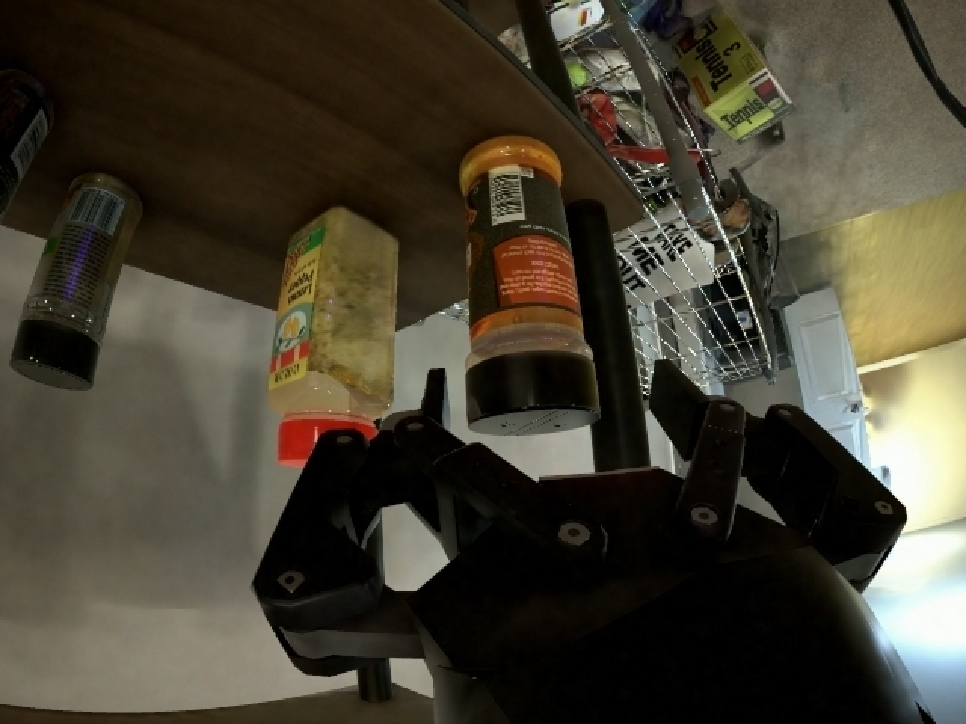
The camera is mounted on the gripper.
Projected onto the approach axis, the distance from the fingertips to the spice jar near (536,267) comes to 2 cm.
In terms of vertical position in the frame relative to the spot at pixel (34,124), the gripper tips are further down.
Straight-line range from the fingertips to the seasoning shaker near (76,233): 26 cm.
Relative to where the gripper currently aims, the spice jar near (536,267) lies 0 cm to the left and 4 cm up.
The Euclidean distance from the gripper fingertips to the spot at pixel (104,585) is 42 cm.
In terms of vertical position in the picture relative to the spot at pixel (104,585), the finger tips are further up.
